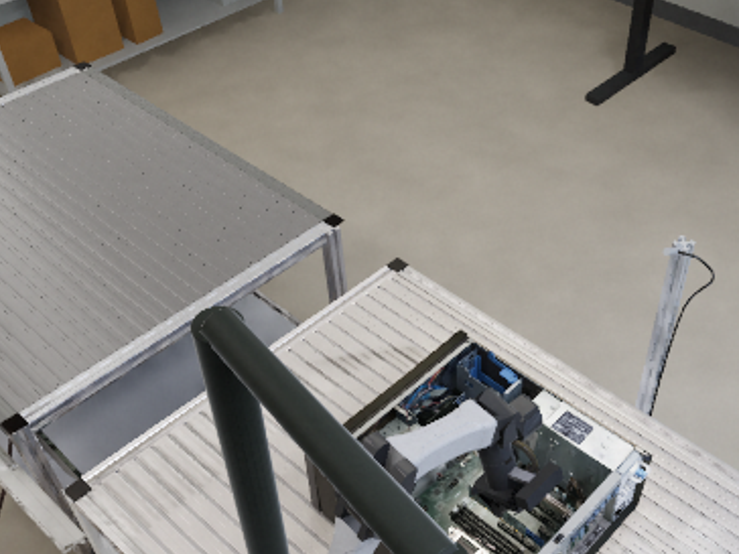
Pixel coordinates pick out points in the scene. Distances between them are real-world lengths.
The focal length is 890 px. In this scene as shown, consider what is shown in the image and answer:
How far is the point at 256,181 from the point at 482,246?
1051mm

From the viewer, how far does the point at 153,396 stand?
262.6 centimetres

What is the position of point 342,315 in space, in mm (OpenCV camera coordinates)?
(-62, 91, 2097)

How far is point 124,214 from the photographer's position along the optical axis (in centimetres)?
242.0

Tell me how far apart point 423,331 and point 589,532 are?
631mm

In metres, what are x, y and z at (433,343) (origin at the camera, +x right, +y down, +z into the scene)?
(0.146, 0.152, 2.011)

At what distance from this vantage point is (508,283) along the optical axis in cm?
309.9

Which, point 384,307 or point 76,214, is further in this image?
point 76,214

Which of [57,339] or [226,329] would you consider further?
[57,339]

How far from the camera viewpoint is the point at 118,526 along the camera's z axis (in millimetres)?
1722

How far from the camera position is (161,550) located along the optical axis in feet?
5.494

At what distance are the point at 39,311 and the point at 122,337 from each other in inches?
8.98

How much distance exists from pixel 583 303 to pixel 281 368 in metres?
2.615

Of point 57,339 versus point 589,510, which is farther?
point 57,339

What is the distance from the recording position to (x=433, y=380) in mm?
1734

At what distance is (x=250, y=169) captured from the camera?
254.1 centimetres

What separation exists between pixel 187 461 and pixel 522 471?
2.366 feet

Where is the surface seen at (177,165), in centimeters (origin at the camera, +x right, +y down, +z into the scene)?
(-52.8, -30.9, 257.2)

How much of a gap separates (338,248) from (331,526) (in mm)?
885

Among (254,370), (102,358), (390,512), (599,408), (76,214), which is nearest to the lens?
(390,512)

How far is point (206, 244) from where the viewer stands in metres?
2.313

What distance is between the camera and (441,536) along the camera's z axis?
17.14 inches

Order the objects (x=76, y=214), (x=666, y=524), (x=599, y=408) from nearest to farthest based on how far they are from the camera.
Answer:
(x=666, y=524), (x=599, y=408), (x=76, y=214)
